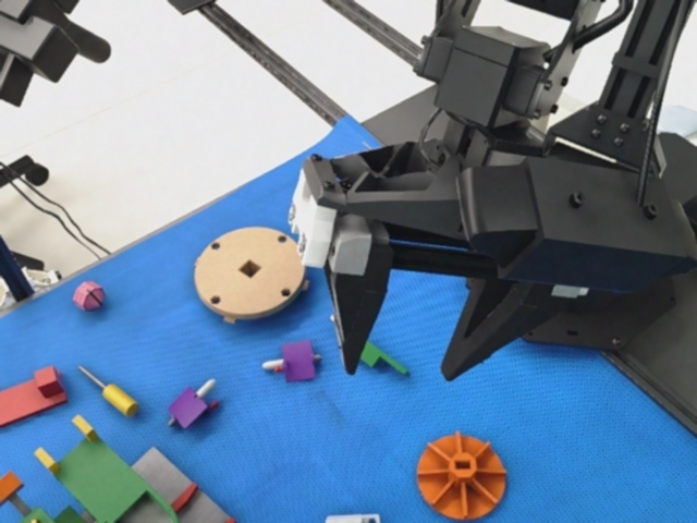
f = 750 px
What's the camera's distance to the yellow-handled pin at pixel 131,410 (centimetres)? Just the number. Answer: 69.1
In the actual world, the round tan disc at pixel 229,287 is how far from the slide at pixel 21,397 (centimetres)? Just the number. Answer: 22.1
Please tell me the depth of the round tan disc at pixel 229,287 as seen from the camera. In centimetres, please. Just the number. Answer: 75.8
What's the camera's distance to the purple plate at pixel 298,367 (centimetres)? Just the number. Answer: 71.9
